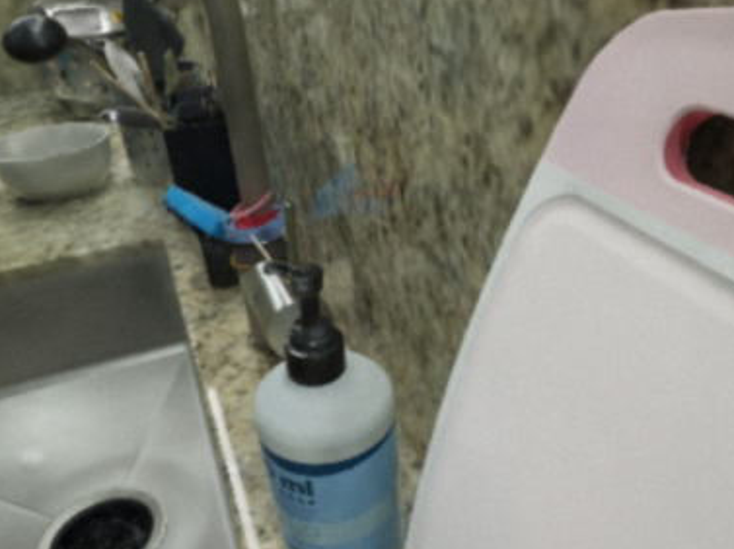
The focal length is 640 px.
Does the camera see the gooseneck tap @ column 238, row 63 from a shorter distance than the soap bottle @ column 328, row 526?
no
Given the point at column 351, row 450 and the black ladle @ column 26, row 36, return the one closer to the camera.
the point at column 351, row 450
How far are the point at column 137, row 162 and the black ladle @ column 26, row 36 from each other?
about 207 mm
